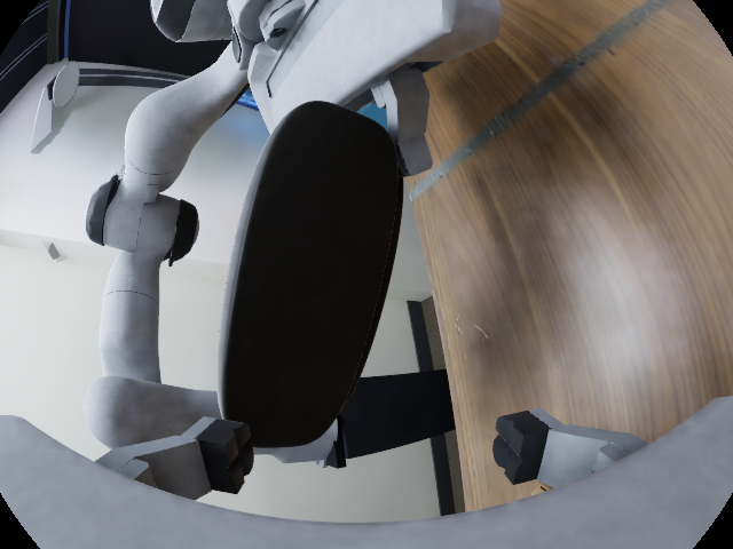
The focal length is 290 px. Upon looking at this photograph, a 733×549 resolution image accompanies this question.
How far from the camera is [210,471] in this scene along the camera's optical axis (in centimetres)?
6.0

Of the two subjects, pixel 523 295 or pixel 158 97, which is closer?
pixel 523 295

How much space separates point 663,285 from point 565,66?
0.716 ft

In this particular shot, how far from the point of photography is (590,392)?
16.1cm

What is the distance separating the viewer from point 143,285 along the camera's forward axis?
15.31 inches

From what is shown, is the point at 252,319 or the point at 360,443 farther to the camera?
the point at 360,443

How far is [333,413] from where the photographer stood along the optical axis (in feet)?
0.43

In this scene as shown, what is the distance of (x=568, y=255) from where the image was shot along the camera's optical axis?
194 millimetres

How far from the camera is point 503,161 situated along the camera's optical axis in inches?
10.04

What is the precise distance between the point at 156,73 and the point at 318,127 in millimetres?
1777

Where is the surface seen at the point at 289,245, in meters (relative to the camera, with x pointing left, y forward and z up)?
(0.027, 0.100, 0.010)

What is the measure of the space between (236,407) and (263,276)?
0.06 m

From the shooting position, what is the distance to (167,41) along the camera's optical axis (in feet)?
3.03

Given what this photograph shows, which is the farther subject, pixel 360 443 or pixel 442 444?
pixel 442 444

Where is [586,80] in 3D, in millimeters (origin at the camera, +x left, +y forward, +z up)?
(-199, 171, 176)

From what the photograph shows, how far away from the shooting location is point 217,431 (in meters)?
0.07

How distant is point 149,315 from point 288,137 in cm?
44.7
